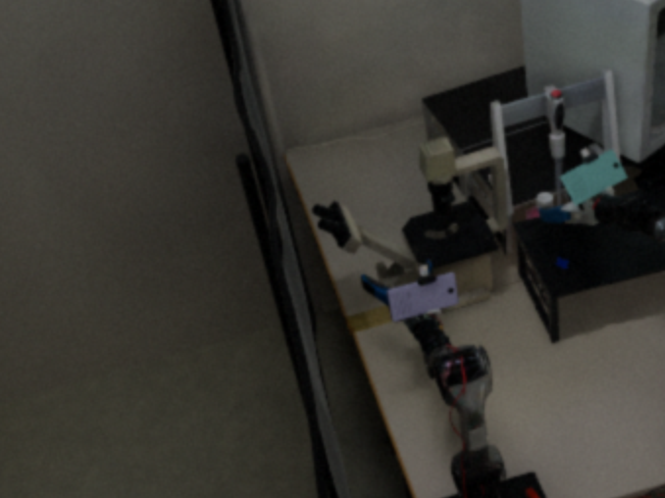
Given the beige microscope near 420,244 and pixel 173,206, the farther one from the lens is pixel 173,206.
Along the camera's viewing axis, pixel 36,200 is 10.0 ft out.
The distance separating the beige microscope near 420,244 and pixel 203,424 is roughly 4.0 ft.
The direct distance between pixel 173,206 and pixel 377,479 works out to 3.3 ft.
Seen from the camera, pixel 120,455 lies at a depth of 11.1 ft.
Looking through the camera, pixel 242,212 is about 10.7 ft away.
